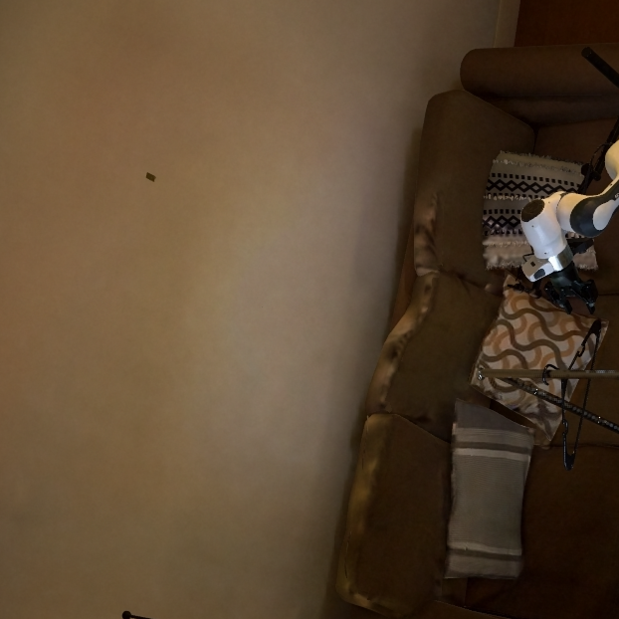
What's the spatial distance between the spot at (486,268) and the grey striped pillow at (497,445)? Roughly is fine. 0.7 m
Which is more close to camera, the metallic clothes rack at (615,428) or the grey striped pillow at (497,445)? the metallic clothes rack
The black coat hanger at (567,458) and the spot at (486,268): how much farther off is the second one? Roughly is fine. 1.3 m
